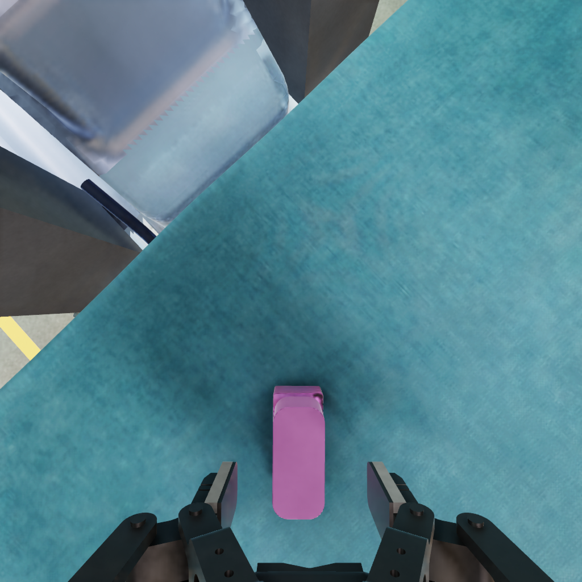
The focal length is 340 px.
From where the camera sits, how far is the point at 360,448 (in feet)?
0.724

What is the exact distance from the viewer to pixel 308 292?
224 mm

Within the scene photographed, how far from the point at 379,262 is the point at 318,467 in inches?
5.06

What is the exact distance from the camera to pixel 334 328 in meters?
0.223

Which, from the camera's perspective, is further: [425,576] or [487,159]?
[487,159]

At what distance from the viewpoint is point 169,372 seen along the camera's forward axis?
0.222 m

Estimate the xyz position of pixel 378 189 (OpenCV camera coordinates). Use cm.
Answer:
(5.8, -6.7, 22.6)

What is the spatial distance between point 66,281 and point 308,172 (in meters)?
0.385

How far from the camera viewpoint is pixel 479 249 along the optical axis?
22.5cm

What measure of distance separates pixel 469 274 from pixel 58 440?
28.8 centimetres

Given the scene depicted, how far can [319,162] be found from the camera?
22.6 centimetres

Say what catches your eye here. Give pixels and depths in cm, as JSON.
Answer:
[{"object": "purple block", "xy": [288, 422], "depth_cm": 18.3}]

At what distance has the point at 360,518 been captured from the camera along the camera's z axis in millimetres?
220

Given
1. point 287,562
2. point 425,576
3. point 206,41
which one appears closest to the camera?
point 425,576

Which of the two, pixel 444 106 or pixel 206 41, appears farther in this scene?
pixel 206 41

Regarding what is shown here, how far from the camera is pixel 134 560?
0.341ft

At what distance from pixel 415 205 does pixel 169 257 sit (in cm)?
16.6

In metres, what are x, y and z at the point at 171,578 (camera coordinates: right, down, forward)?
(-0.040, 0.097, 0.115)
